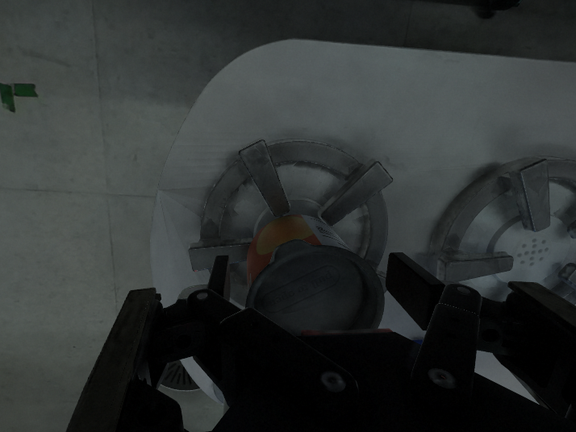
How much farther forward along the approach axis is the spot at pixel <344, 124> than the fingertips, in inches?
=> 1.8in.
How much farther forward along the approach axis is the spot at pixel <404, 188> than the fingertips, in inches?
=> 1.8in.
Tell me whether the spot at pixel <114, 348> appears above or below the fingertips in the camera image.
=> Below.
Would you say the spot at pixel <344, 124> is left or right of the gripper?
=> Right.
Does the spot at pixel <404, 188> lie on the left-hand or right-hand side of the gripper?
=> Right.
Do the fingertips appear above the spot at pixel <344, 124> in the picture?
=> No.
